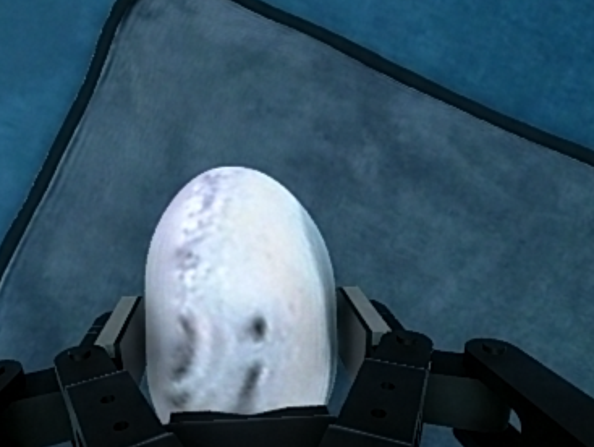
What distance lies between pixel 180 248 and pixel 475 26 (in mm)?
191

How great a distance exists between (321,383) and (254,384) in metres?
0.023

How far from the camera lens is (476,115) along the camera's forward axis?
23.4 cm

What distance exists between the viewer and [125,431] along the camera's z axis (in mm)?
67

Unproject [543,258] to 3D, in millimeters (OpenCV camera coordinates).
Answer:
(111, 20, 228)

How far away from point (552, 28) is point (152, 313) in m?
0.235

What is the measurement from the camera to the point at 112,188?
0.200 m

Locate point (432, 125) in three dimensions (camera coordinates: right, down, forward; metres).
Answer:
(0.060, -0.042, 0.229)

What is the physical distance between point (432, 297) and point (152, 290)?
0.134 metres

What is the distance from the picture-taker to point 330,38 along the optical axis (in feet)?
0.747

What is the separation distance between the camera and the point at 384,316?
138mm

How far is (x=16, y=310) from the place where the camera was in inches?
7.27

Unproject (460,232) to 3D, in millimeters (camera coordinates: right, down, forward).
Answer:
(73, 7, 223)

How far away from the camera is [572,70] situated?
0.251 meters

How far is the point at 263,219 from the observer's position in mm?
138

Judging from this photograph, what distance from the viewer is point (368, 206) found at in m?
0.218
